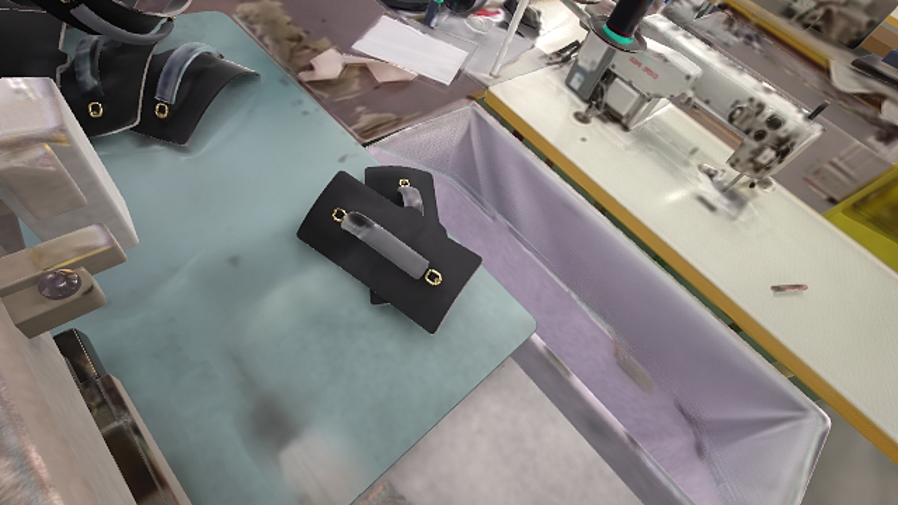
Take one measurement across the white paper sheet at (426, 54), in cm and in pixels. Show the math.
Real size: about 23.9 cm
Edges: (367, 31), (460, 68)
Apparent size = sqrt((460 - 367)^2 + (68 - 31)^2) = 100 px
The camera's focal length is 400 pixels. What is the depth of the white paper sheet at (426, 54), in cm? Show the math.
Depth = focal length * real size / apparent size = 400 * 23.9 / 100 = 95.6 cm
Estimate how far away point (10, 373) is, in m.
0.138
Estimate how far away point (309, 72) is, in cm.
82.6
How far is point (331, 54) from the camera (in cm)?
88.1
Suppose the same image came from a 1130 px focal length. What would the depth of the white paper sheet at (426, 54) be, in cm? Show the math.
Depth = focal length * real size / apparent size = 1130 * 23.9 / 100 = 270.1 cm
